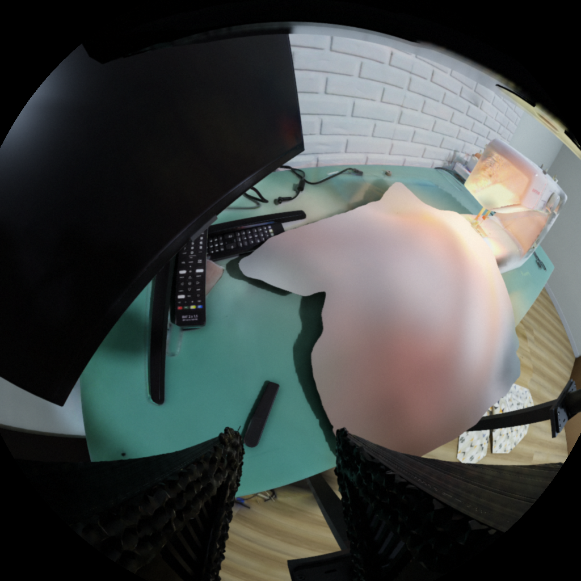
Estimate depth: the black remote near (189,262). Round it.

0.31 metres

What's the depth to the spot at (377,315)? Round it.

0.28 metres

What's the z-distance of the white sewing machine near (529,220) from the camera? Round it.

0.29 metres

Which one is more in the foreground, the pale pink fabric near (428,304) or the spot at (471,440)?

the pale pink fabric near (428,304)

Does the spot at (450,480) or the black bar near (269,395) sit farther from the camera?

the black bar near (269,395)

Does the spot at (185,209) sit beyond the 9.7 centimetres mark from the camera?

yes

